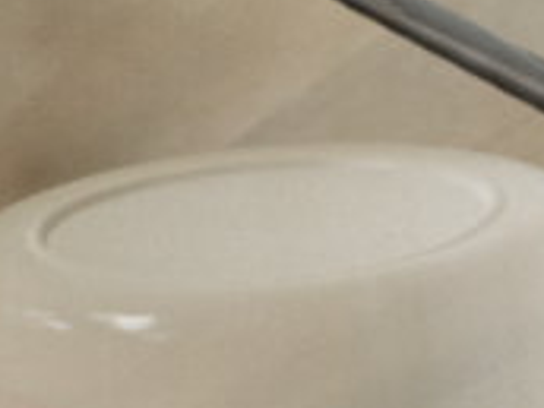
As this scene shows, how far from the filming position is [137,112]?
0.673 feet

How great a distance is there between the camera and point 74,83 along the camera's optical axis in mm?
198

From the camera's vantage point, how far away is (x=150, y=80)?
20.0 centimetres

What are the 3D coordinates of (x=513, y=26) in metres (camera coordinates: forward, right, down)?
(0.203, 0.037, -0.028)

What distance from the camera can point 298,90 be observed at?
20.6 cm

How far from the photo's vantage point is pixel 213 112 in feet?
0.681

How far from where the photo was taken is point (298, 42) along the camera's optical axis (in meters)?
0.199

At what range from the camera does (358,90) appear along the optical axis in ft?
0.683

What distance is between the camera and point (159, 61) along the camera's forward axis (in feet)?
0.648

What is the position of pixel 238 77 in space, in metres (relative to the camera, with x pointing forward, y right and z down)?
(0.202, -0.006, -0.021)

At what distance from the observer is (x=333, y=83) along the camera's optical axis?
206 mm
